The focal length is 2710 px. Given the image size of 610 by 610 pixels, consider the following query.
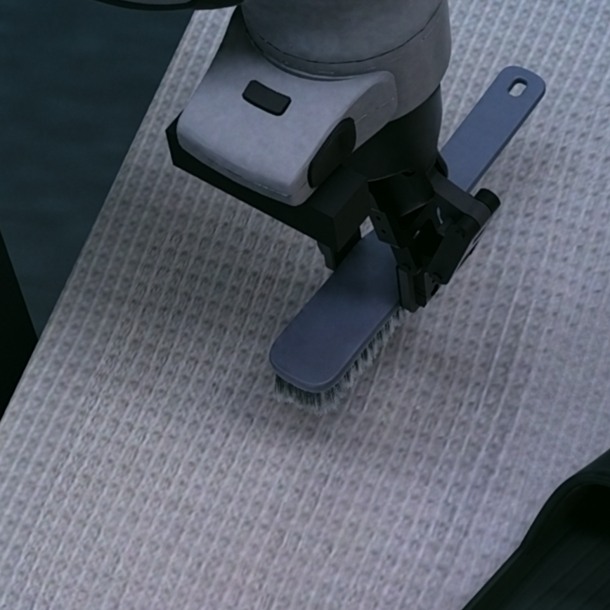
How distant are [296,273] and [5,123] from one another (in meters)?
1.053

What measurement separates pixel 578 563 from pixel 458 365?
0.444ft

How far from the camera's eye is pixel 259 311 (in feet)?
4.582

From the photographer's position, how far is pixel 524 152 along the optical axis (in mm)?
1435

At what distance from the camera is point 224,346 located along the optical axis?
1387 millimetres

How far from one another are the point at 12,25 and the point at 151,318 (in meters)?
1.124

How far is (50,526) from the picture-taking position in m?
1.340

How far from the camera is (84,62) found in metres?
2.445

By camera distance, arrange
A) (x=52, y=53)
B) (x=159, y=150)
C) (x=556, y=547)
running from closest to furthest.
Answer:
(x=556, y=547)
(x=159, y=150)
(x=52, y=53)

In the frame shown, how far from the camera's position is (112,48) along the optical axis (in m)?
2.451

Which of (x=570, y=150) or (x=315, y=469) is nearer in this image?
(x=315, y=469)

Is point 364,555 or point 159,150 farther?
point 159,150

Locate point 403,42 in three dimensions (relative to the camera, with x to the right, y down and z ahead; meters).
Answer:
(0.041, -0.109, 1.131)

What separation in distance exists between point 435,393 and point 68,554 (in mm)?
200

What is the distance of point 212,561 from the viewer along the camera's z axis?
1319 millimetres

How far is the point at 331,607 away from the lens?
1299mm

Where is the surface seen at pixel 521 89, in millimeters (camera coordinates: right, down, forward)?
(116, -116, 1458)
